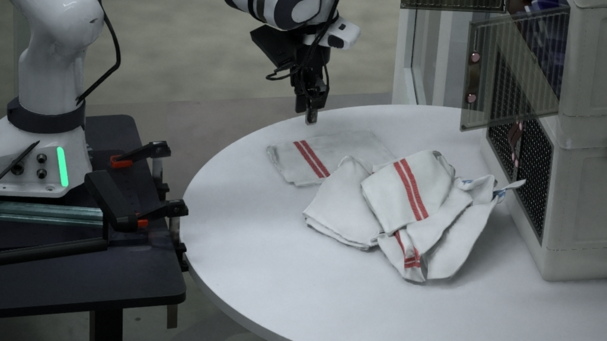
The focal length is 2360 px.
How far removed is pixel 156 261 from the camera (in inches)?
156.80

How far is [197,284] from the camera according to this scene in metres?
4.084

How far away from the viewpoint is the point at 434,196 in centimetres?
419.9

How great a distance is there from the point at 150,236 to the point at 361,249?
38.6 centimetres

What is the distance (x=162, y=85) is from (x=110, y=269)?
2275mm

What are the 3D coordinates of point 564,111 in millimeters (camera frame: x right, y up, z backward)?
(437, 100, -3947)

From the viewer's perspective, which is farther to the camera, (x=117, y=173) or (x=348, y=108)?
(x=348, y=108)

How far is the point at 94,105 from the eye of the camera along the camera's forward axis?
19.956 feet

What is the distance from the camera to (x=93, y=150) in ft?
14.093

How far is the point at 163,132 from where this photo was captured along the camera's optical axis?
5.981m

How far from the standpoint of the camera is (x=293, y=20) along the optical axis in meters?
4.229

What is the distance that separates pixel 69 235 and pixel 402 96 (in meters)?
1.789

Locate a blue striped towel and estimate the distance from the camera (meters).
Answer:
(478, 192), 4.203 meters

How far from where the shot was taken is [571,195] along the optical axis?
402.5 centimetres

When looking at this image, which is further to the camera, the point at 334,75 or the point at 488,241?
the point at 334,75

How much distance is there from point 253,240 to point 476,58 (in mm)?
585

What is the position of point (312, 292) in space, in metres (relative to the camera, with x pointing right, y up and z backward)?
(0.016, -0.210, -4.043)

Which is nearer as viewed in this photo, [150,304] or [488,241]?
[150,304]
